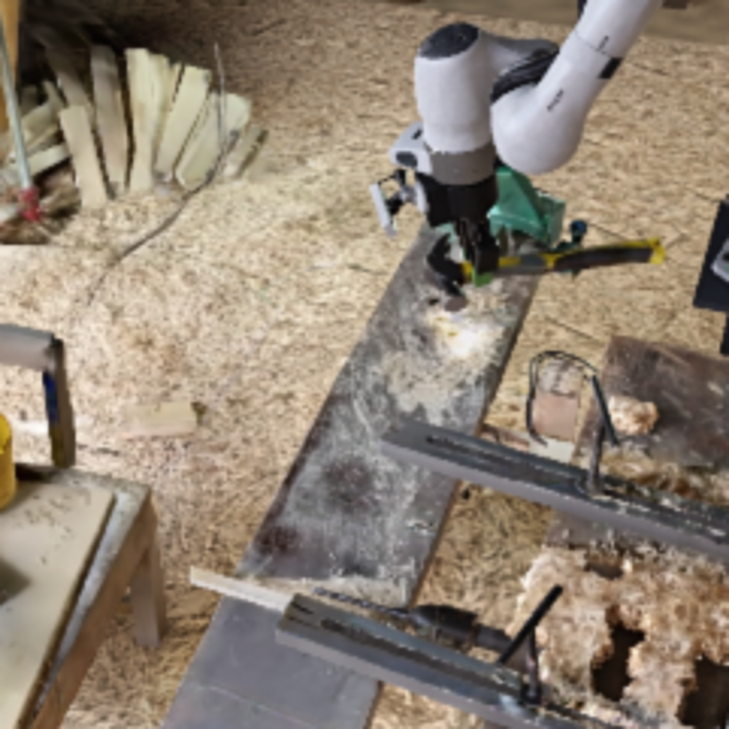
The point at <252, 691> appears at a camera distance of 1.62 m.
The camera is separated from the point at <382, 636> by 1.51 m.
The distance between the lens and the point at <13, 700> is 1.81 m.
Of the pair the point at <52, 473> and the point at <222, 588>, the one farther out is the point at <52, 473>.
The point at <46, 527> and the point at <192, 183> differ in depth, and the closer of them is the point at <46, 527>.
